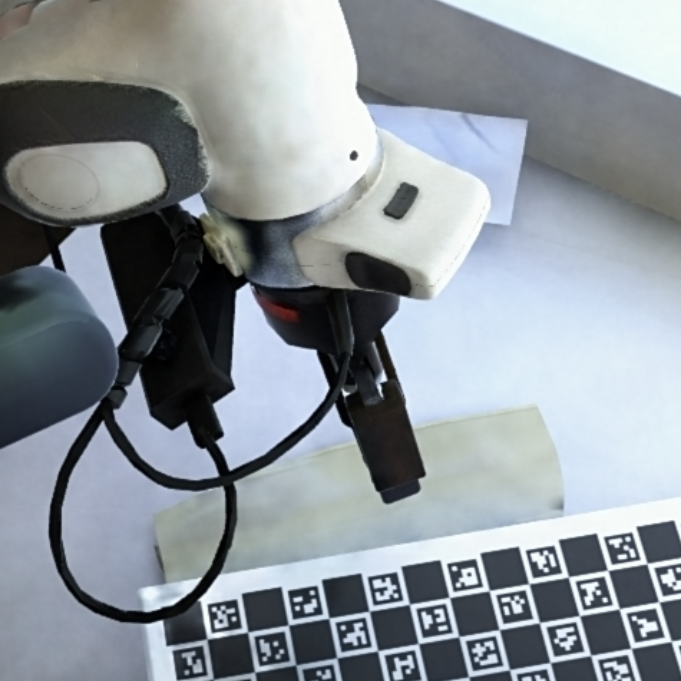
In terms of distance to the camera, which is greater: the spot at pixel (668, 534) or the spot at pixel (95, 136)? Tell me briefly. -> The spot at pixel (668, 534) is more distant.
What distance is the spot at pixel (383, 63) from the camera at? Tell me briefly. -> Roughly 1.140 m from the viewpoint.
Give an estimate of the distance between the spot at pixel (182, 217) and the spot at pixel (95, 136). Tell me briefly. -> Somewhere around 0.109 m.
